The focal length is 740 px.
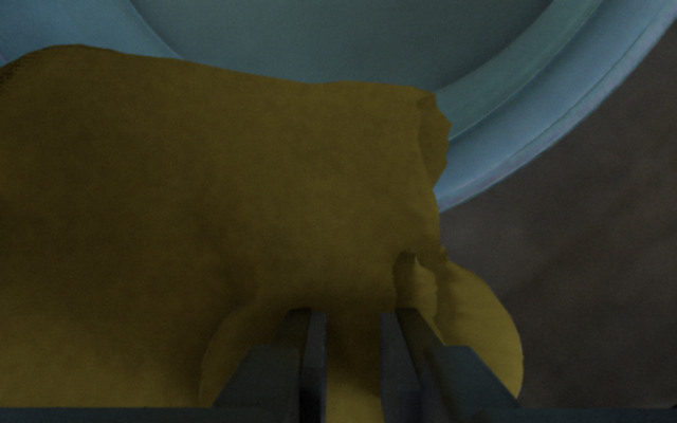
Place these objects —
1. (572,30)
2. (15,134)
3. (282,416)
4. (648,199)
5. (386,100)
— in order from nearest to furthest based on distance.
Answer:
(282,416)
(15,134)
(386,100)
(572,30)
(648,199)

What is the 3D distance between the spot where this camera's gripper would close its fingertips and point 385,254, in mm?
22

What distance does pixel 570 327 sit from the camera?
15.33 inches

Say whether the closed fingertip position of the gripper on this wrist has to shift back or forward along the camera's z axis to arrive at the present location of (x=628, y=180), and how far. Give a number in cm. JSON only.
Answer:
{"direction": "forward", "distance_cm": 21.1}

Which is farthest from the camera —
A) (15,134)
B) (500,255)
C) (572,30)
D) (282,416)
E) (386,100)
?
(500,255)

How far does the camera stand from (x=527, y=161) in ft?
0.796

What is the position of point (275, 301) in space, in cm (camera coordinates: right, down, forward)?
(-1.2, 1.8, 14.6)

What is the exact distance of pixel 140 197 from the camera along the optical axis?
15.4 cm

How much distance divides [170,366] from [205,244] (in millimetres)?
28

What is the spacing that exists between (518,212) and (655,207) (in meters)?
0.065

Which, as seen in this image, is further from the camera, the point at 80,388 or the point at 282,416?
the point at 80,388

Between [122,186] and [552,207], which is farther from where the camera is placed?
[552,207]

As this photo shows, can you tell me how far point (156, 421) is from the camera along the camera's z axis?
2.44 inches

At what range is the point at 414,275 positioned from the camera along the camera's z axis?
0.151 meters

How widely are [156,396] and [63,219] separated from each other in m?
0.042

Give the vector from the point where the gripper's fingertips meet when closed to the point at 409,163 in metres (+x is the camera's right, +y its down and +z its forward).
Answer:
(0.013, -0.039, 0.011)

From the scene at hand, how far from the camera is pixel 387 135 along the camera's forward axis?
163mm

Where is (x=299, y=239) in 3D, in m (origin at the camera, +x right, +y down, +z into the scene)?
(-0.008, 0.006, 0.154)

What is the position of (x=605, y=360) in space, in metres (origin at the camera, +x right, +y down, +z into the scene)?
(0.141, 0.078, 0.388)

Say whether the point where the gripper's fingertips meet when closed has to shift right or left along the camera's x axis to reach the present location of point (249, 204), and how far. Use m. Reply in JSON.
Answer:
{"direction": "left", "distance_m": 0.022}

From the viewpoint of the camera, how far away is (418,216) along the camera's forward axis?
156mm

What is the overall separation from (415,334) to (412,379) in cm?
2.3

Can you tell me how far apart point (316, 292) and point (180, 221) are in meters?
0.033

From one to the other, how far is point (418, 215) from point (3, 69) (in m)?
0.102

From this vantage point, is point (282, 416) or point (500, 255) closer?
point (282, 416)

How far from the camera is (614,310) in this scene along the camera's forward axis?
379 mm

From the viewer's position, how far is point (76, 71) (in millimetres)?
161
